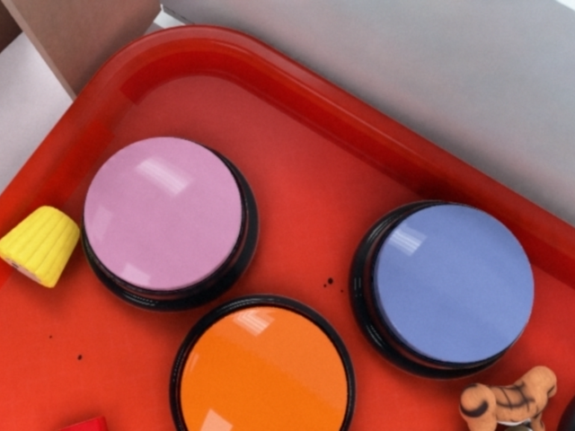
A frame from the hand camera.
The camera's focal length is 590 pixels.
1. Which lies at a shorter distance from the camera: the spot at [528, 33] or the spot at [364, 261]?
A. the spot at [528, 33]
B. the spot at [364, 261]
A
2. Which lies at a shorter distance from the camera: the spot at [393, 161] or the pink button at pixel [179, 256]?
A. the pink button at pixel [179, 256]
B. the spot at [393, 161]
A
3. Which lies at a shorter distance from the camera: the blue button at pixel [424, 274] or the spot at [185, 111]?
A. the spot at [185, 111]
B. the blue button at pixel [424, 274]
B
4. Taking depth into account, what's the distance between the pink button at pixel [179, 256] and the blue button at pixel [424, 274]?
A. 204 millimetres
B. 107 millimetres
B
